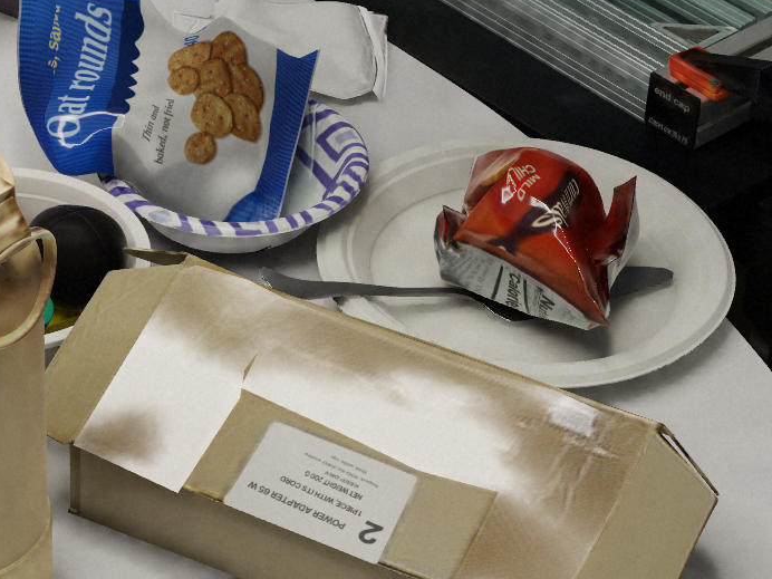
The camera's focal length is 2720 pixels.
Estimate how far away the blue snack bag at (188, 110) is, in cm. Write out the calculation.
Real span: about 16.9 cm
Edges: (16, 56), (296, 145)
Span in the image = sqrt((296 - 16)^2 + (145 - 56)^2) = 294 px
Depth = focal length * real span / span in the image = 2720 * 16.9 / 294 = 156.4 cm
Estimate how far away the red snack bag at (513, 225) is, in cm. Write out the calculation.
Real span: about 10.3 cm
Edges: (442, 205), (629, 258)
Span in the image = sqrt((629 - 442)^2 + (258 - 205)^2) = 194 px
Depth = focal length * real span / span in the image = 2720 * 10.3 / 194 = 144.4 cm
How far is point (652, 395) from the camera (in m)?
1.400
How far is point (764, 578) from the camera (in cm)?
128.9
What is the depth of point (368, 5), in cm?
171.3
